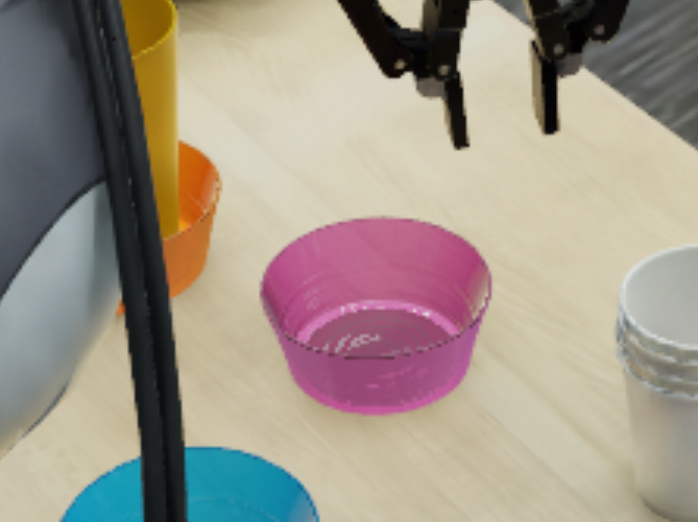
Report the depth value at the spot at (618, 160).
From where the picture was taken, the spot at (618, 160) is about 1.40 m away.
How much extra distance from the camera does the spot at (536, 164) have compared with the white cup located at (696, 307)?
The extra depth of the spot at (536, 164) over the white cup located at (696, 307) is 0.25 m.
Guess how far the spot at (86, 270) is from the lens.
Looking through the camera, the spot at (86, 270) is about 0.46 m away.
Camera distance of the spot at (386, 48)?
Seen from the camera, the spot at (386, 48) lies at a depth of 0.98 m.
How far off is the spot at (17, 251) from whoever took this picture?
Seen from the camera, the spot at (17, 251) lies at a depth of 0.45 m.
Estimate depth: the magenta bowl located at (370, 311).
The camera is separated from the magenta bowl located at (370, 311) by 1.29 m.
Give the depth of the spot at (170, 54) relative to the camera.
The spot at (170, 54) has a depth from the camera of 1.25 m.
